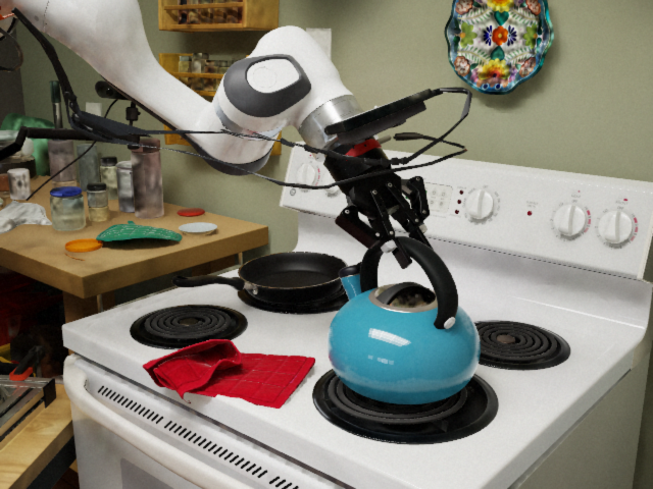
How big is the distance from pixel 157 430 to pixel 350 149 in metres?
0.519

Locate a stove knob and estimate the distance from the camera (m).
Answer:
(484,208), 1.282 m

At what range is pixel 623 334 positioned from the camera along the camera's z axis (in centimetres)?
119.1

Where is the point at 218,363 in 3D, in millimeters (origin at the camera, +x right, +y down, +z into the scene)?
(-148, 164, 1014)

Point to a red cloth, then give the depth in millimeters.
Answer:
(208,372), 1009 millimeters

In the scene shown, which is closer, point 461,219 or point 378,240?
point 378,240

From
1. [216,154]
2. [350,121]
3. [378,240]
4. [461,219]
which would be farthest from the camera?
[461,219]

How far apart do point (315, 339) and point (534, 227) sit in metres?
0.411

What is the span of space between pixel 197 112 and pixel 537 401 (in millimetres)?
601

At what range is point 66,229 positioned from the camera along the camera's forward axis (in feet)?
5.969

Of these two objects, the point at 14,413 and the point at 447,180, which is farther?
the point at 447,180

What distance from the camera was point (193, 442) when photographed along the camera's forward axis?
1.048m

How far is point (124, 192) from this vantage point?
6.517 ft

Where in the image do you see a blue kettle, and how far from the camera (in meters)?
(413, 340), 0.895 meters

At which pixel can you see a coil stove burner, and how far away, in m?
[502,349], 1.120 m

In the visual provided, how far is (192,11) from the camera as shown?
70.72 inches

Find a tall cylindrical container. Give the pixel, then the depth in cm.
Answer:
(151,164), 190.6 cm

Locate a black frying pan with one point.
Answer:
[302, 268]

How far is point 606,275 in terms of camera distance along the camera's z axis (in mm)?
1215

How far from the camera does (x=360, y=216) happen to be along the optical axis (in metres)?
1.454

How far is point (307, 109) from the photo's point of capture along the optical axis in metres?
0.945

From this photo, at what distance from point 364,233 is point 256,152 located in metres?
0.186

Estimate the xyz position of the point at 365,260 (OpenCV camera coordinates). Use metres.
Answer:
(0.053, 0.021, 0.995)
